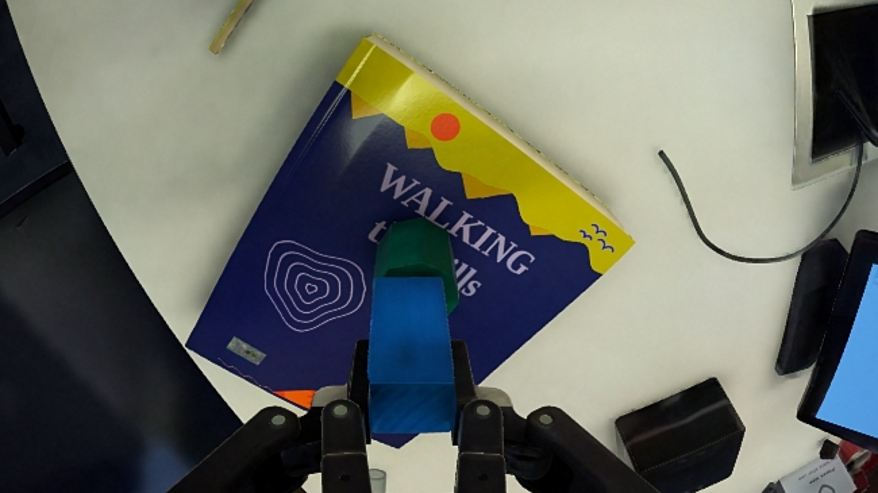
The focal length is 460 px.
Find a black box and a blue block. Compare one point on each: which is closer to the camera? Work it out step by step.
Black box: pixel (689, 447), depth ≈ 33.1 cm
Blue block: pixel (426, 372), depth ≈ 14.9 cm
Comparison: 14.9 < 33.1
Answer: blue block
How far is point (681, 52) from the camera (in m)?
0.229
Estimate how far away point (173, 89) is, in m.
0.244
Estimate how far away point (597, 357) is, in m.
0.352
